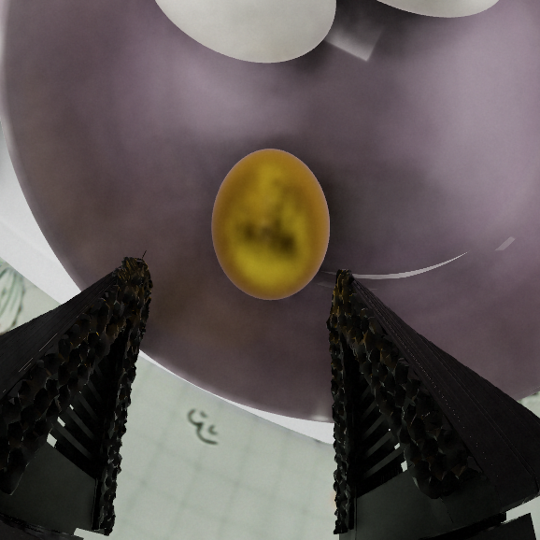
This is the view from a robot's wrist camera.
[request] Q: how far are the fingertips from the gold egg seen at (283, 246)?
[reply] 1.8 centimetres
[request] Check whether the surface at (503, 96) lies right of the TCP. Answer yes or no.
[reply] yes
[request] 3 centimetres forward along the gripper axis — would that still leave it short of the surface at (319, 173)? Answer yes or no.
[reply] yes
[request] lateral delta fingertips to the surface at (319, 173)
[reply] right by 2.9 centimetres
